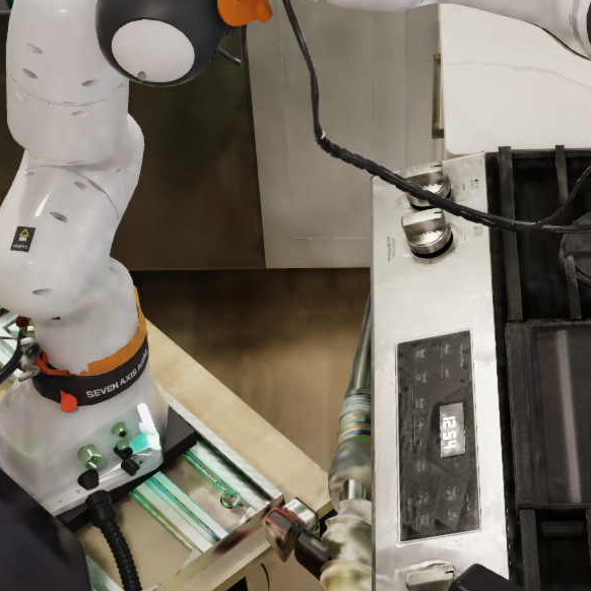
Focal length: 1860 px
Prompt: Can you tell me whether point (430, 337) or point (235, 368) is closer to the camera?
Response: Pretty sure it's point (430, 337).

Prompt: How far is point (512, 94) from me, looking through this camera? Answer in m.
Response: Estimated at 2.17 m.

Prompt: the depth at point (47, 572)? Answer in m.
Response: About 1.83 m from the camera.

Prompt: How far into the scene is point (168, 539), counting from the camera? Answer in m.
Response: Around 2.03 m.

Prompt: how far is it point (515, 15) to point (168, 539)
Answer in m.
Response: Close to 0.72 m.

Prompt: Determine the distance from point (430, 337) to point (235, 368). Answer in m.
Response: That's roughly 1.17 m.

